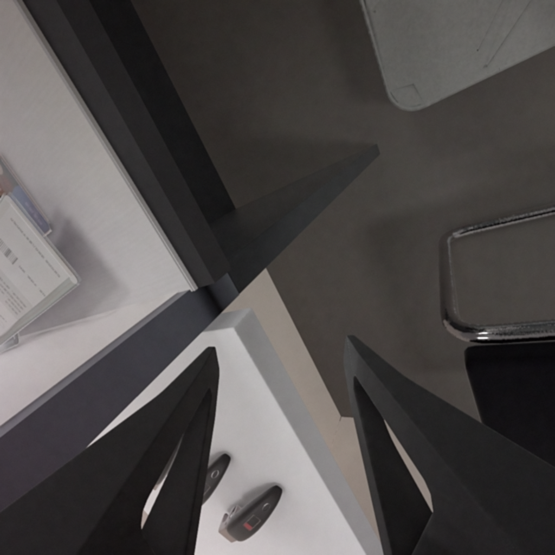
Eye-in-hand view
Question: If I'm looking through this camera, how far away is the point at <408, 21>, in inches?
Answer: 17.9 in

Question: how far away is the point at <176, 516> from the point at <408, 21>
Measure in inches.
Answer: 25.0 in

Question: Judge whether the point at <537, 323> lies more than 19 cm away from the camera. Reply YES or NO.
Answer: YES

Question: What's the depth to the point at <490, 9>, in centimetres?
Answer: 41.4 cm

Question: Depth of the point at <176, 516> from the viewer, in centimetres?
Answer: 8.3 cm

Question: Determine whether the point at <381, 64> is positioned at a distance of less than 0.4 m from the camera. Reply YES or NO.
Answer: NO

